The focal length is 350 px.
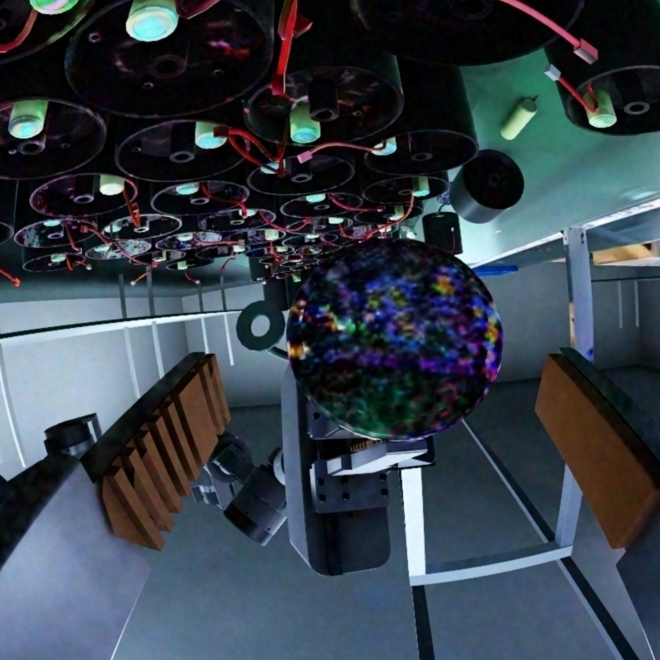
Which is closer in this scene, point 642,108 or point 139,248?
point 642,108

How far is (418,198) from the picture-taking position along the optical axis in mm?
310

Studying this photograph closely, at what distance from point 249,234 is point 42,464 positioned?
0.388 metres

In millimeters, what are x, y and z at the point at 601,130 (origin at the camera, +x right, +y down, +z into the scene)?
(141, -114, 131)

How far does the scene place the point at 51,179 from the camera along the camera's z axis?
14.3 cm

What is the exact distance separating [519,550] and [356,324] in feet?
3.922

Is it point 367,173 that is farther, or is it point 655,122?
point 367,173

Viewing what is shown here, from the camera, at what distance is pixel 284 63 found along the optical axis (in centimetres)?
7.9

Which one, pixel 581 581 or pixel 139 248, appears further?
pixel 581 581

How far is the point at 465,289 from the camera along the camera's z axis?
11.6cm

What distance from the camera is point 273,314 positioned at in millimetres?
127

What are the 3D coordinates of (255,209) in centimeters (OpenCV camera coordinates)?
(-6.5, -10.5, 29.1)

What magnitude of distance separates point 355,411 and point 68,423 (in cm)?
58.5

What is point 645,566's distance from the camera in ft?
0.083

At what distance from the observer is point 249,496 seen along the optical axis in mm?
336

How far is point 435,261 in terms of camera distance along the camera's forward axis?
0.122 m

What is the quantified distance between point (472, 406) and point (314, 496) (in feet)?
0.327
